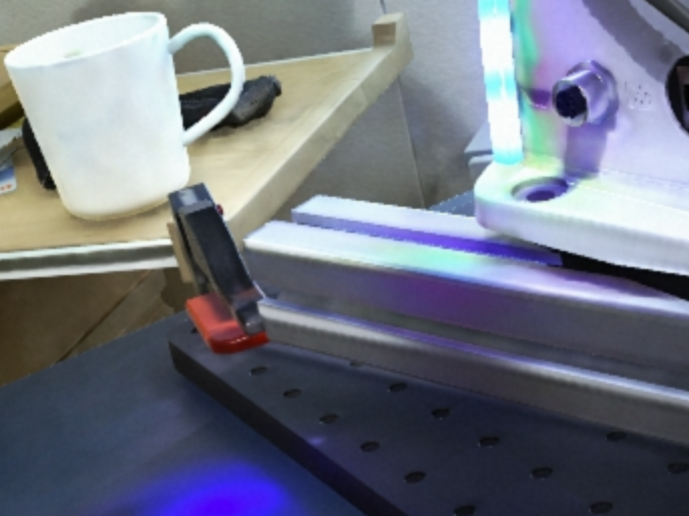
Measured in 3D, the distance from point (111,460) to the white mug seen at (125,119) is 14.8 inches.
Looking at point (667,330) and the white mug seen at (125,119), the camera sits closer to point (667,330).
Between point (440,51) and point (73,123), the one that lies farther from the camera is point (440,51).
